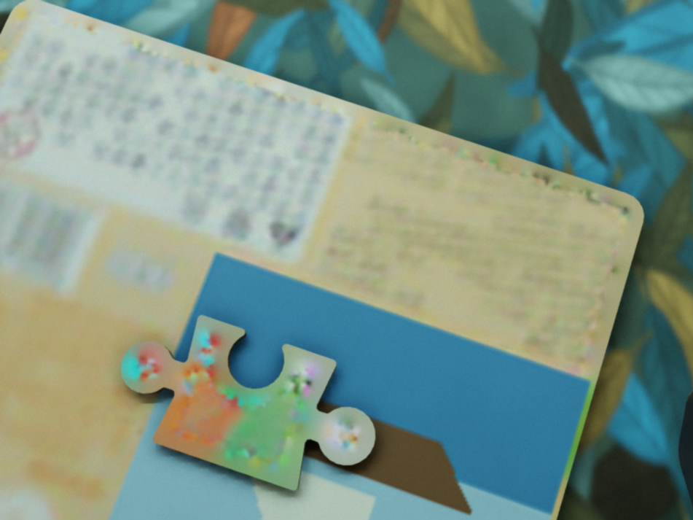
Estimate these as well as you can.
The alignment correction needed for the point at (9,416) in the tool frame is 6.8 cm left and 3.5 cm down.
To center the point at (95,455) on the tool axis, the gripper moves 5.0 cm left and 4.1 cm down.
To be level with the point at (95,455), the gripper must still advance 4.9 cm.
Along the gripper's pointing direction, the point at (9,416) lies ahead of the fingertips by 5.4 cm.
